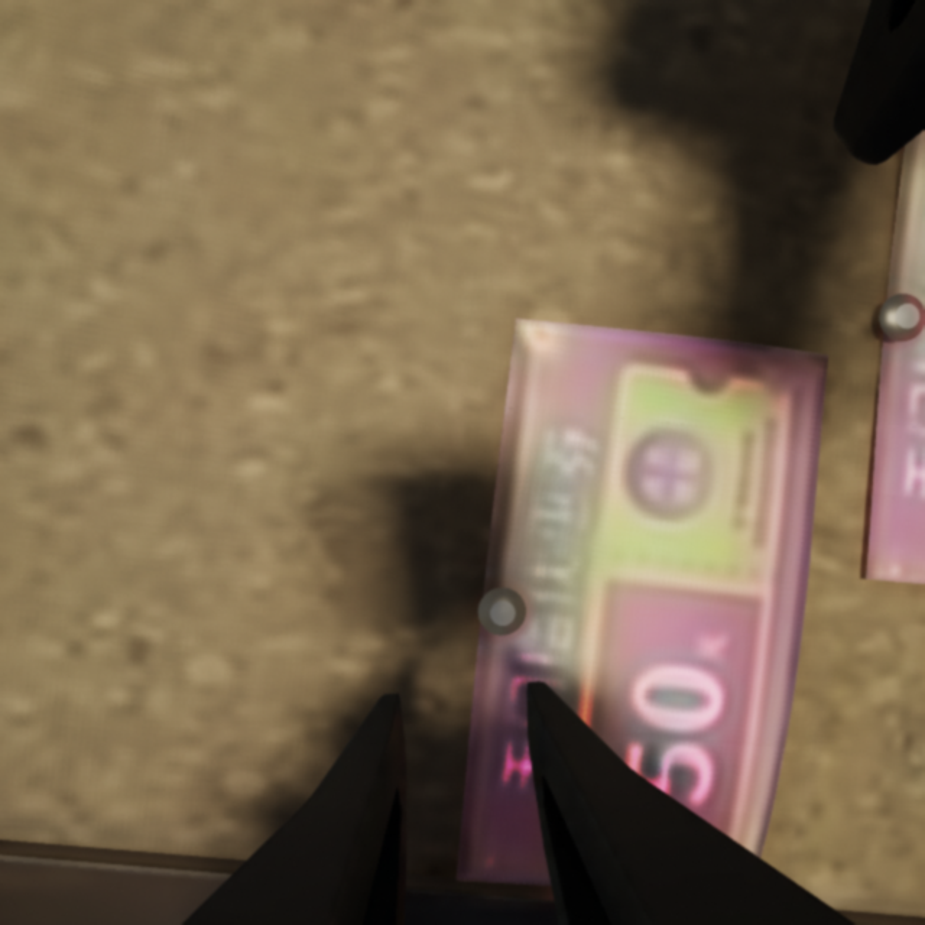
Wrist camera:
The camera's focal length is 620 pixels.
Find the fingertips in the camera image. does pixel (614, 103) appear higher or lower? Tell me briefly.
Pixel (614, 103) is higher in the camera image.
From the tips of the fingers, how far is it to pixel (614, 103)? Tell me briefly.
roughly 0.133 m
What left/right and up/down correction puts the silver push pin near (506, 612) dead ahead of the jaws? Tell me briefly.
Shift it 0.011 m to the right and 0.002 m up.
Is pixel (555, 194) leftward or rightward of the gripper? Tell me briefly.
From what I can see, right.
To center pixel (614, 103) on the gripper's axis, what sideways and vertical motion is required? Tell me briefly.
It's 0.038 m to the right and 0.107 m up.
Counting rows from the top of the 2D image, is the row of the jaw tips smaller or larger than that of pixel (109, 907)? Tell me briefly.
The row number is smaller for the jaw tips.
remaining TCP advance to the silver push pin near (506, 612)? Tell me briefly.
About 0.028 m, forward only.
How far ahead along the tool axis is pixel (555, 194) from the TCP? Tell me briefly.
About 0.063 m along the axis.
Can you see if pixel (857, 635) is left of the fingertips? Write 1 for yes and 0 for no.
0
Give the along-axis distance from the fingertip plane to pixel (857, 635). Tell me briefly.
Pixel (857, 635) is 0.029 m ahead.
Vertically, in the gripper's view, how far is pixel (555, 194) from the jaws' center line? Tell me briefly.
About 0.088 m up.
